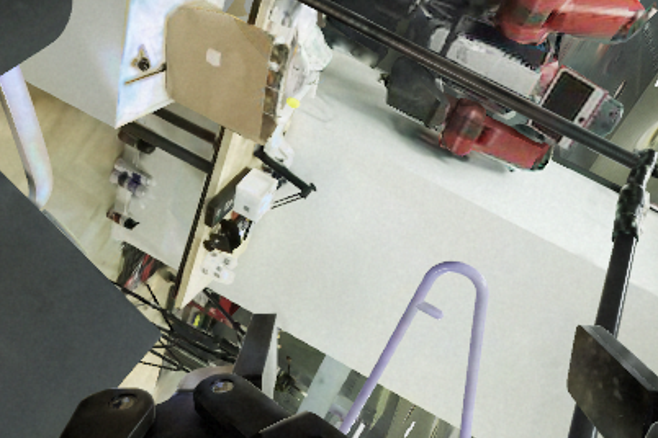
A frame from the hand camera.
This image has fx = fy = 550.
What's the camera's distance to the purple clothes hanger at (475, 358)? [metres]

0.329

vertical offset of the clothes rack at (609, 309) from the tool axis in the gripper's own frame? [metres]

down: 0.137

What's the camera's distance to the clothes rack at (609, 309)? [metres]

0.523

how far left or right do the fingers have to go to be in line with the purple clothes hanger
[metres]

right: 0.059

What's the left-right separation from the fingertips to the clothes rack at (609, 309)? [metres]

right: 0.239

